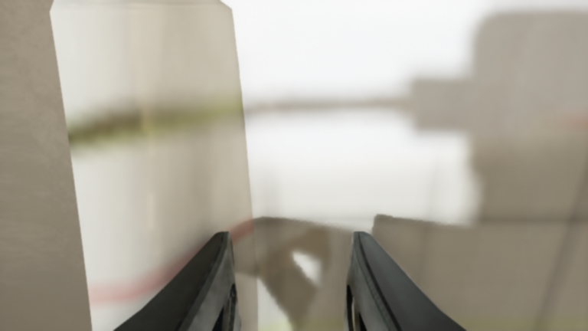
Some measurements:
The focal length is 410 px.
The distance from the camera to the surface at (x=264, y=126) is 10 cm.
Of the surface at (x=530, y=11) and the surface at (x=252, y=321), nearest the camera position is the surface at (x=530, y=11).
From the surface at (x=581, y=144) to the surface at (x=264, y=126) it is 8 cm.
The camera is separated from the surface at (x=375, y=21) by 9 cm.
